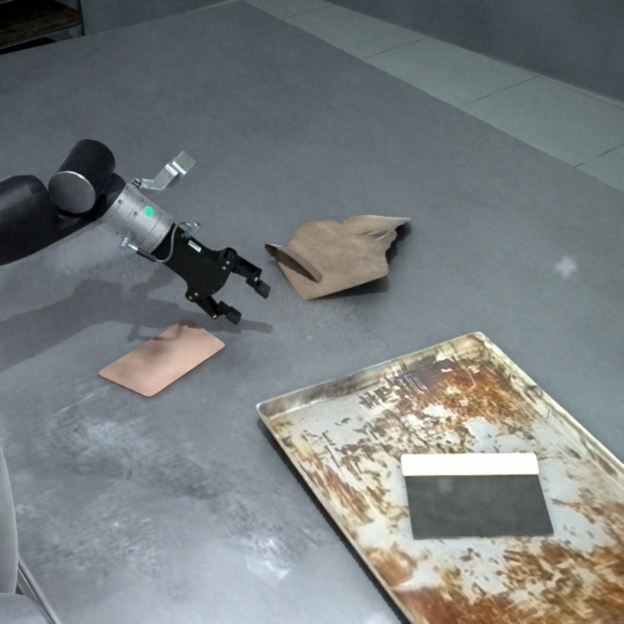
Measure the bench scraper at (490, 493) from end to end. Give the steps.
Actual size ≈ 14.6 cm
Edges: (407, 495), (542, 493)
Size in pixels = √((542 − 407)² + (495 − 493)²) = 135 px
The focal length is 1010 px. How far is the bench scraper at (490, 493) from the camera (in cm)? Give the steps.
Depth = focal length × actual size / size in pixels = 1010 × 14.6 / 135 = 109.2 cm
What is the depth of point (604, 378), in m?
1.249
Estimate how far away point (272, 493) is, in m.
1.090
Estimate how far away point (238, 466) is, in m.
1.124
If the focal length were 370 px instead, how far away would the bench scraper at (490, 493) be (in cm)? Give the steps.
Depth = focal length × actual size / size in pixels = 370 × 14.6 / 135 = 40.0 cm
